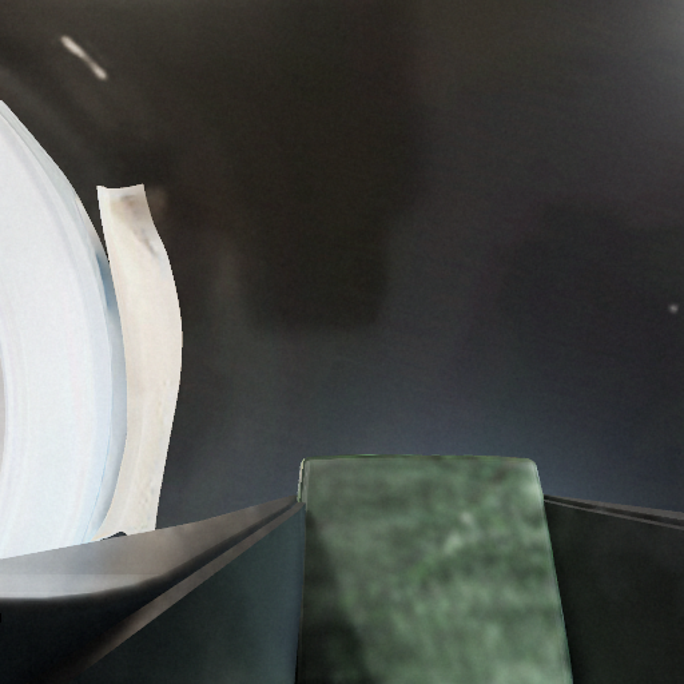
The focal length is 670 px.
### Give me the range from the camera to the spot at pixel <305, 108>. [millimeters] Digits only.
160

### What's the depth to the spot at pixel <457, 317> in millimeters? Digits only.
163

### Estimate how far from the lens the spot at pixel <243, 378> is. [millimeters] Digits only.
163

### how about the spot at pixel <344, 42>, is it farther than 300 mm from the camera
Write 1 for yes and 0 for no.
0

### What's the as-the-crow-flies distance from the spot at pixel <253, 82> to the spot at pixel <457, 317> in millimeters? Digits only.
75

